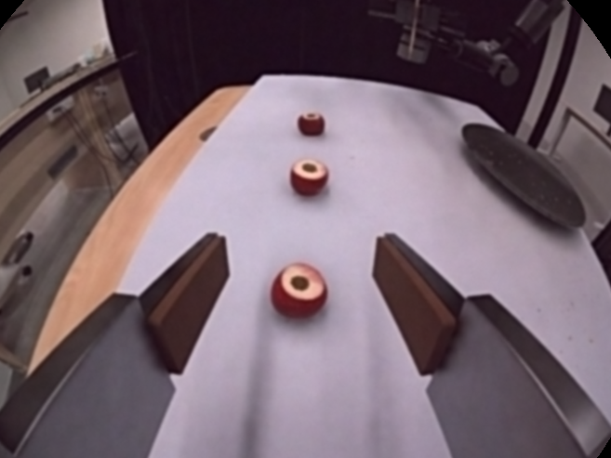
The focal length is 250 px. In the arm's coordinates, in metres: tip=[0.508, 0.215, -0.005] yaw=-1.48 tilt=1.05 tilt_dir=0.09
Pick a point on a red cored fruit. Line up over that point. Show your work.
Red cored fruit: at (299, 301)
Spot straight below the gripper: (299, 313)
Error right in the image ~ 0.000 m
Error up in the image ~ 0.004 m
Image right, in the arm's axes = (cos(yaw), sin(yaw)) = (cos(-1.48), sin(-1.48)) = (0.091, -0.996)
Image up, in the arm's axes = (-sin(yaw), cos(yaw)) = (0.996, 0.091)
Move = error right * image right + error up * image up = 0.000 * (0.091, -0.996) + 0.004 * (0.996, 0.091) = (0.004, 0.000) m
New position = tip + move = (0.508, 0.215) + (0.004, 0.000) = (0.512, 0.215) m
Distance to move = sqrt(0.004**2 + 0.000**2) = 0.004 m
Lined up before the move (within 0.02 m)? 0.004 < 0.02, so yes
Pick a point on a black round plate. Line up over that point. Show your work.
Black round plate: at (539, 182)
Spot straight below the gripper: (299, 313)
Error right in the image ~ 0.322 m
Error up in the image ~ 0.156 m
Image right, in the arm's axes = (cos(yaw), sin(yaw)) = (cos(-1.48), sin(-1.48)) = (0.091, -0.996)
Image up, in the arm's axes = (-sin(yaw), cos(yaw)) = (0.996, 0.091)
Move = error right * image right + error up * image up = 0.322 * (0.091, -0.996) + 0.156 * (0.996, 0.091) = (0.185, -0.307) m
New position = tip + move = (0.508, 0.215) + (0.185, -0.307) = (0.693, -0.092) m
Distance to move = sqrt(0.185**2 + (-0.307)**2) = 0.358 m
Lined up before the move (within 0.02 m)? 0.358 >= 0.02, so no
